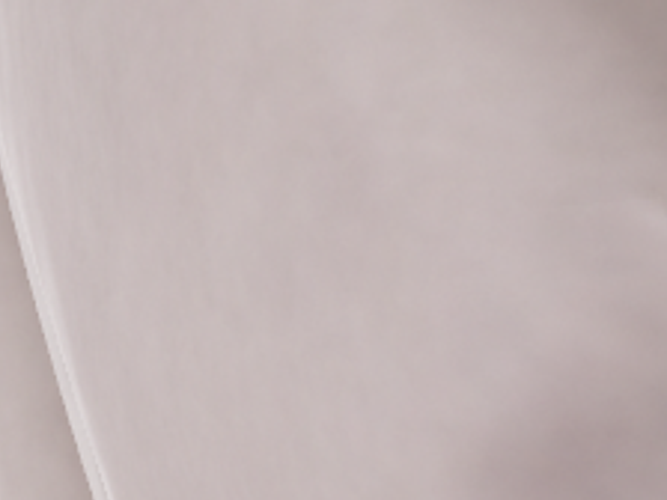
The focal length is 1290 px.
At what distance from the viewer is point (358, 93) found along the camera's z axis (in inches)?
5.61

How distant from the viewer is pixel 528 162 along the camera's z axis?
0.406 ft

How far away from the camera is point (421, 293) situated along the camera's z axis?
0.134 metres

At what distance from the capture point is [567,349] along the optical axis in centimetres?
12.0

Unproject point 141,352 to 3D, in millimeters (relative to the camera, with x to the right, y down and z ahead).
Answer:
(-32, 17, 221)

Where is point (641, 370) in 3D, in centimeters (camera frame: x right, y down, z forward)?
(2.8, 1.1, 11.7)

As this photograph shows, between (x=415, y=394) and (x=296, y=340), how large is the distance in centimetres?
2.8

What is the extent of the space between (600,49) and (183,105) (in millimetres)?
79

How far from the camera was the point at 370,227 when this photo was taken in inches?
5.62

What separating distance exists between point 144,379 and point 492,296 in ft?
0.356

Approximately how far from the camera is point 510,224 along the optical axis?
0.408ft

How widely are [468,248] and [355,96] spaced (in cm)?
2.5

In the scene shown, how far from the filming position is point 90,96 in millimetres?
226

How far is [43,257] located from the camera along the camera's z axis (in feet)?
0.941

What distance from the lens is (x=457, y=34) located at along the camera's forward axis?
5.21 inches

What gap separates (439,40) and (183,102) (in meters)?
0.062

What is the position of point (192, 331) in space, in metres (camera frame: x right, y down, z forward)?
(-0.021, 0.012, 0.195)

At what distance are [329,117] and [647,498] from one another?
0.058m
